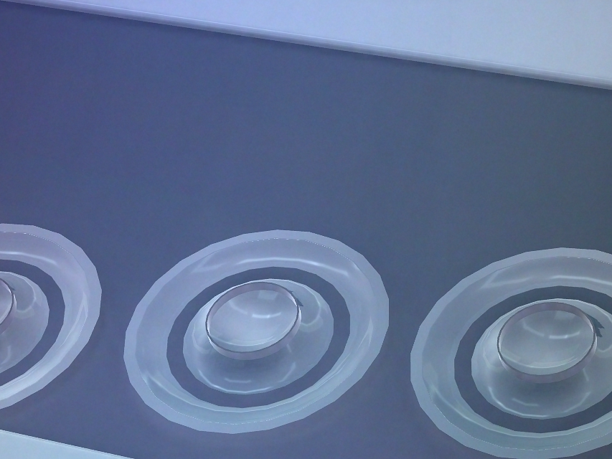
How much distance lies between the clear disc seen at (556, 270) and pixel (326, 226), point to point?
around 5.3cm
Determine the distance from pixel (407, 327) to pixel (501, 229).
around 3.1cm
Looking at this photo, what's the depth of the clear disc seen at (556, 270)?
around 58.6cm
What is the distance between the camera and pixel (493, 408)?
around 56.5cm
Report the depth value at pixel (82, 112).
around 65.1cm
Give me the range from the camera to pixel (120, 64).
around 65.9cm
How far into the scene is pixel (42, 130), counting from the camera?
around 64.9cm
